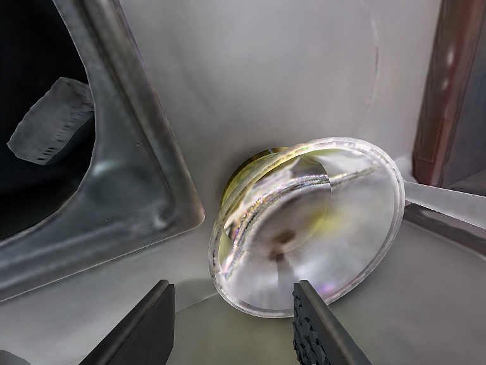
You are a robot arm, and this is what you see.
the tapered tub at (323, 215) along-axis offset from fingertips ... 6.1 cm
side shift to align with the tapered tub ... 6.7 cm to the right
fingers closest to the spot at (59, 201) or the spot at (340, 165) ... the spot at (340, 165)
tool-frame move to the spot at (295, 193) ... 4.3 cm to the right, 4.5 cm up, 5.3 cm forward
